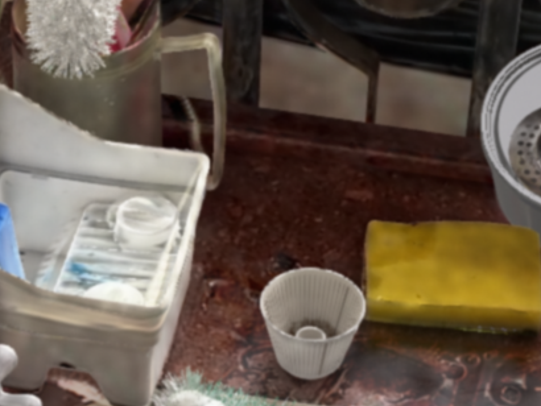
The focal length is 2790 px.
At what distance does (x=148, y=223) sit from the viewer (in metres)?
1.643

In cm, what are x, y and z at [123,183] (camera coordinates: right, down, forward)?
(-8.8, -1.1, 166.1)

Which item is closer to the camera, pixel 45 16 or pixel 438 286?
pixel 45 16

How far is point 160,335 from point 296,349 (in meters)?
0.090

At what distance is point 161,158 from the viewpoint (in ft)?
5.401

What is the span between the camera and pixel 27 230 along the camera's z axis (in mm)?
1695

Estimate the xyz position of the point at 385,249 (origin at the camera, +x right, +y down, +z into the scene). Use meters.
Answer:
(0.070, 0.029, 1.701)

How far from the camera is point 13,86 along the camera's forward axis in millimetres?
1693

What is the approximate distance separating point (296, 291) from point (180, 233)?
0.077 m

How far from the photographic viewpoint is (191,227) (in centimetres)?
159.3

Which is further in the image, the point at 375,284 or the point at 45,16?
the point at 375,284

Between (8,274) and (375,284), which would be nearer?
(8,274)

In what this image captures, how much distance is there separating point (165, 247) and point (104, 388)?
9.3 centimetres

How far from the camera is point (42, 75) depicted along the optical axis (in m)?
1.649

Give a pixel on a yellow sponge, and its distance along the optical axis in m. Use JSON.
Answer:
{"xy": [407, 261], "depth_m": 1.692}

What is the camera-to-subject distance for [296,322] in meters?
1.664

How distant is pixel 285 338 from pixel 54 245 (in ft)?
0.566

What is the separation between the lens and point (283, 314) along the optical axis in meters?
1.656
